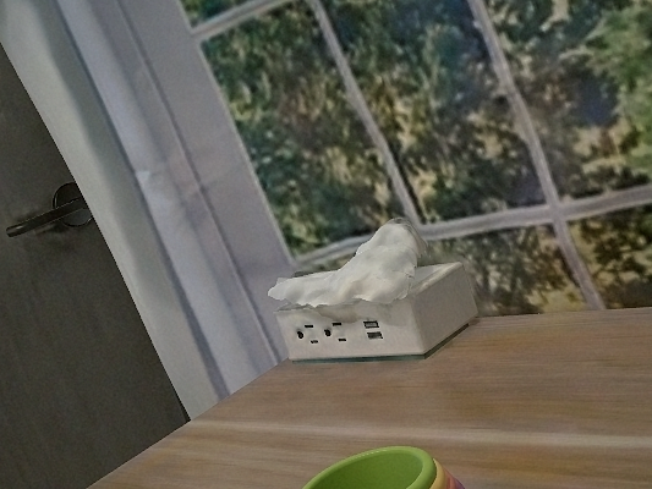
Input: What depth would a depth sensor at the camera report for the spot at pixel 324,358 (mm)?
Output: 789 millimetres
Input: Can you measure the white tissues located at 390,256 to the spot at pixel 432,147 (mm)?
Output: 82 millimetres
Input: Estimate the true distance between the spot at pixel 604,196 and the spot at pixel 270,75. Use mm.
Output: 288 millimetres
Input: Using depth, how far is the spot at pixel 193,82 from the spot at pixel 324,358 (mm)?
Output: 253 millimetres
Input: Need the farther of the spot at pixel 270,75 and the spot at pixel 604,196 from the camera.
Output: the spot at pixel 270,75
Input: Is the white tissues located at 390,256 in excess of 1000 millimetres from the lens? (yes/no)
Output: no
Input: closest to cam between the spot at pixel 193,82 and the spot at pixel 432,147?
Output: the spot at pixel 432,147
